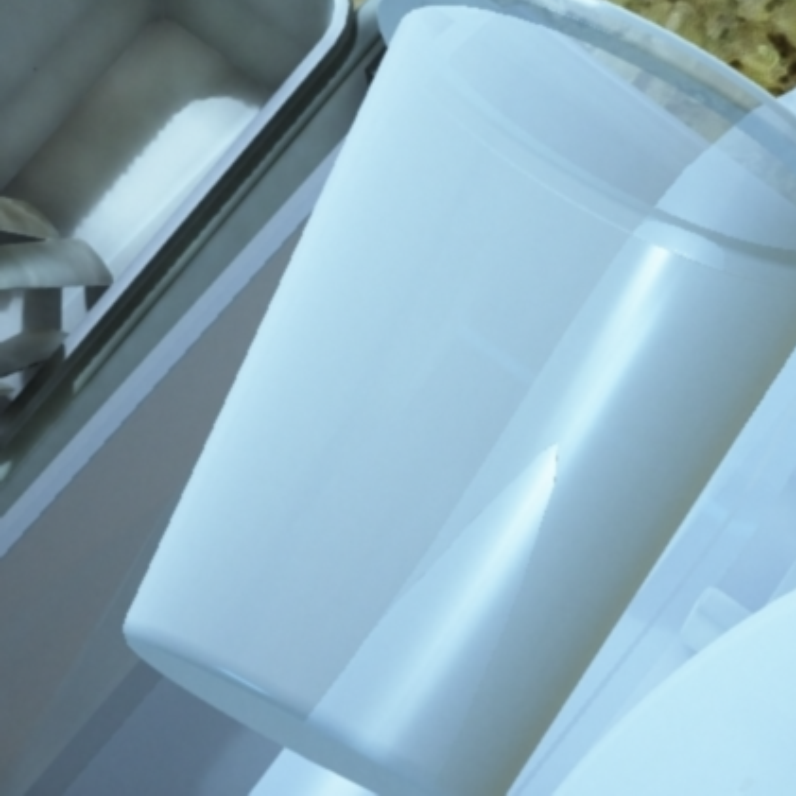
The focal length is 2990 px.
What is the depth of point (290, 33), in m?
0.58
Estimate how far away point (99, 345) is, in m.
0.52
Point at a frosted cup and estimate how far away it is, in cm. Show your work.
Position in the image: (545, 320)
Edge pixels: (314, 763), (678, 36)
Size in pixels = √((678 - 314)² + (763 - 36)²) = 813 px
Physical size ≈ 10.0 cm
Depth = focal length × physical size / size in pixels = 2990 × 10.0 / 813 = 36.8 cm
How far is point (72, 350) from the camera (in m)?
0.52
